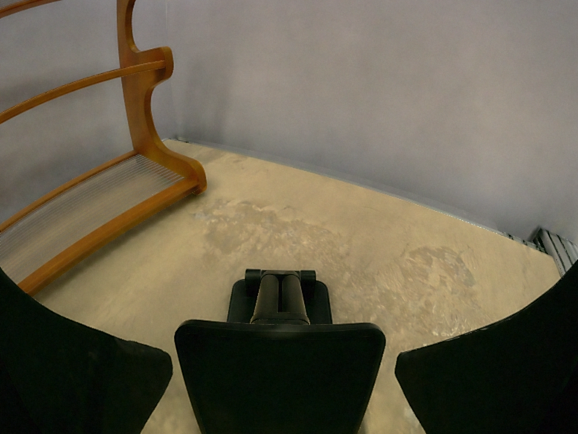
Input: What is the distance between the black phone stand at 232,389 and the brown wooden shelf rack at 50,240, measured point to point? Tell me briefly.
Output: About 25.9 centimetres, straight-line.
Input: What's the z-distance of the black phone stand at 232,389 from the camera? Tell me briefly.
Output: Approximately 7.0 centimetres.
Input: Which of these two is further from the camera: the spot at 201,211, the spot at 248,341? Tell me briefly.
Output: The spot at 201,211 is the farther one.
